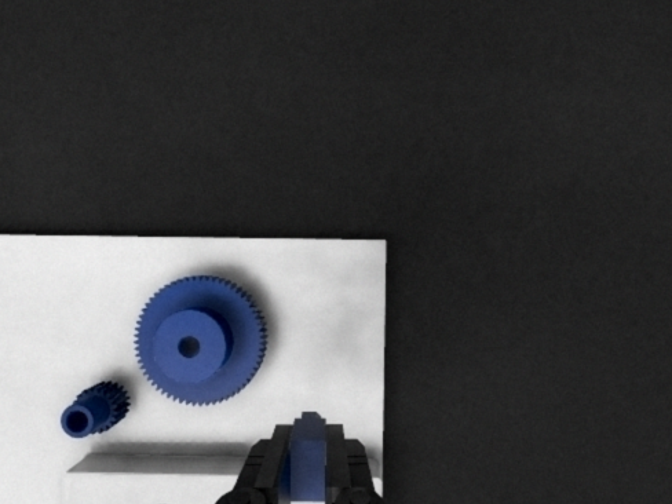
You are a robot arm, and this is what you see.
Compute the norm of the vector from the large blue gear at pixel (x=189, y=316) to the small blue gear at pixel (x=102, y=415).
Around 6.3 centimeters.
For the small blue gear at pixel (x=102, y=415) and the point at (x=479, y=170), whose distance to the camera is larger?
My answer is the point at (x=479, y=170).
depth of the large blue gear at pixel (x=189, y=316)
Roughly 13.5 centimeters.
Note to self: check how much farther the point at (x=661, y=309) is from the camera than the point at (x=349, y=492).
9.4 centimeters.
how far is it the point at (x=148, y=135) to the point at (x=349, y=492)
The distance is about 18.3 centimeters.
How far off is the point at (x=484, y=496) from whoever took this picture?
Close to 16.0 centimeters.
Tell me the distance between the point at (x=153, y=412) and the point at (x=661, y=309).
Just about 26.8 centimeters.
